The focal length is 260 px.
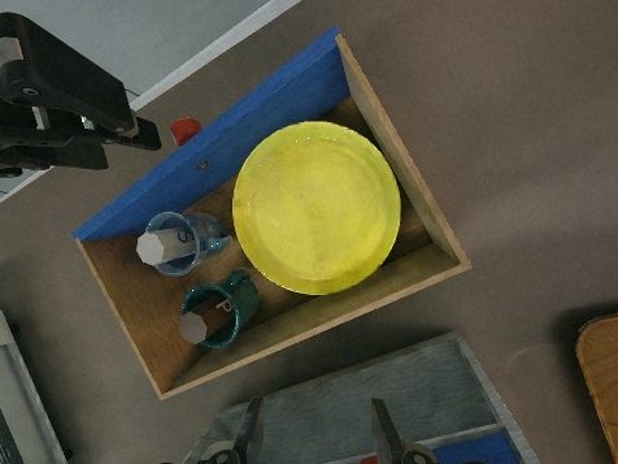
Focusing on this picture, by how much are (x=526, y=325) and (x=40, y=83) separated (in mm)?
428

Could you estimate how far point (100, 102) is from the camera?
13.0 centimetres

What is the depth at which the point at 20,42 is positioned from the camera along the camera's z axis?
0.10 metres

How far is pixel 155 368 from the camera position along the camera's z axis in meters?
0.30

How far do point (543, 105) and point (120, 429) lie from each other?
78.6 cm

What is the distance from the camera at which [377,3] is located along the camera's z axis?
285mm

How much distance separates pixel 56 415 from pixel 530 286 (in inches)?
32.90

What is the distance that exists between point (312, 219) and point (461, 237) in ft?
0.56

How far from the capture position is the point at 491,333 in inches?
11.77

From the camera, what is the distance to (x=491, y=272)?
29.1 centimetres

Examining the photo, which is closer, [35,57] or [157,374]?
[35,57]

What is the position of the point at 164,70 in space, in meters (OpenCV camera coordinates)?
(-0.628, -0.704, 1.131)

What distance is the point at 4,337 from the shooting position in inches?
18.91

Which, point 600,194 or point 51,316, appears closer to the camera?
point 600,194

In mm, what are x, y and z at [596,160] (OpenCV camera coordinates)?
(279, -70, 247)

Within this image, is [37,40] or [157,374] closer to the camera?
[37,40]

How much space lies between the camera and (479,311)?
29.9 cm
